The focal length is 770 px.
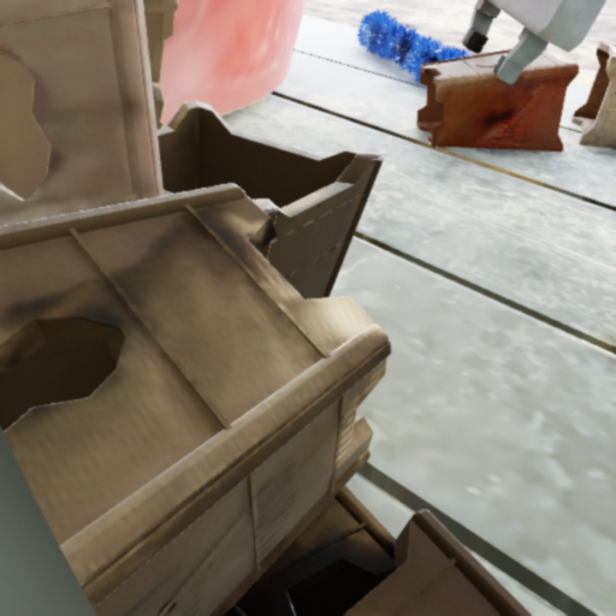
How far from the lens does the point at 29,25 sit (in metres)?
0.204

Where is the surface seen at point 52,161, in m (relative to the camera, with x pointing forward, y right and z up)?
(0.210, -0.069, 0.040)

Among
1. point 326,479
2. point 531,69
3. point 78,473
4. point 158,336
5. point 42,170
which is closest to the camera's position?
point 78,473

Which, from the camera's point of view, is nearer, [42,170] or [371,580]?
[371,580]

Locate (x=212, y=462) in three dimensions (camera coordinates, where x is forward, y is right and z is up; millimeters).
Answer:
(144, -18, -29)

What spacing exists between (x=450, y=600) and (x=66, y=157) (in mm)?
153

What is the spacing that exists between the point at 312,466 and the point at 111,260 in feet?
0.217

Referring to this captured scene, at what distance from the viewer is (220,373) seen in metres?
0.159

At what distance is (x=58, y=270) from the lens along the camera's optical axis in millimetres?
167

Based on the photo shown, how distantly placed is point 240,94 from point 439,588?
0.621 meters

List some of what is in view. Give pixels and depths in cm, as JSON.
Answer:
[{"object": "blue bristle brush", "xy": [377, 25], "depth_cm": 99.7}]

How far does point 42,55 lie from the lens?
0.206 m

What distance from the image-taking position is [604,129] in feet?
2.454

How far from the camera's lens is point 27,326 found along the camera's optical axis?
157 millimetres

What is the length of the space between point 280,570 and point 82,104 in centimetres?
13.8

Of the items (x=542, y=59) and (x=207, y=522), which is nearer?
(x=207, y=522)

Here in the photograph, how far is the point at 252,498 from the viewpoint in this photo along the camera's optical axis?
162 mm

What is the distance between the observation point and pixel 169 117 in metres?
0.684
